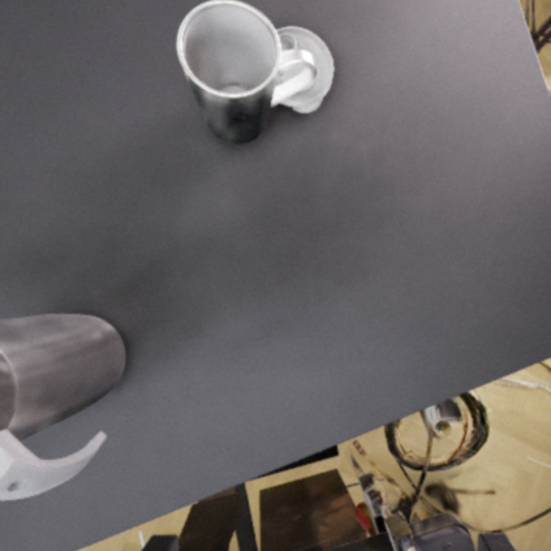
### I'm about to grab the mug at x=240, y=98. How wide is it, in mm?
~121 millimetres.

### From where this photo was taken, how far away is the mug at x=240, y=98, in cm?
~35.6 centimetres.

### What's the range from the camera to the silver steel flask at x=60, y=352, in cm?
~30.7 centimetres.

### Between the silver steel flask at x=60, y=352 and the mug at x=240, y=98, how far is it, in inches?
~9.4 inches.

